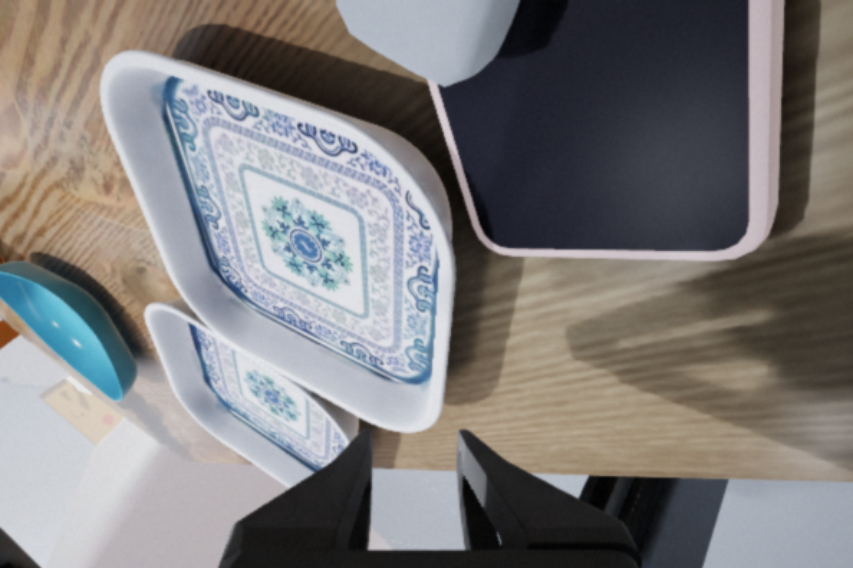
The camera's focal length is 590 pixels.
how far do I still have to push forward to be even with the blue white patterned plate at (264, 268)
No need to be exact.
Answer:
About 11 centimetres.
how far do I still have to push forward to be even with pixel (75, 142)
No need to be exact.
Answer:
About 16 centimetres.
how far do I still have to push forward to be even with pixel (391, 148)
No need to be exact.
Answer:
About 2 centimetres.
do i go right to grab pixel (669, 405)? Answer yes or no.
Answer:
Yes.
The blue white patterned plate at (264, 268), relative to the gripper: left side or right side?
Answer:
Left.
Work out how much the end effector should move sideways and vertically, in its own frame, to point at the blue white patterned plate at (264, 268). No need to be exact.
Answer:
Left 6 centimetres, up 2 centimetres.
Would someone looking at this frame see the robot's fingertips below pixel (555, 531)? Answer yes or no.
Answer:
No.
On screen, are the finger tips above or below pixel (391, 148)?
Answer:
Below.
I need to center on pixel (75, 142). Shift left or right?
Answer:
Left.
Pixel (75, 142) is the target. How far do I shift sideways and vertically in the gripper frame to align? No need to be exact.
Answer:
Left 17 centimetres, up 7 centimetres.
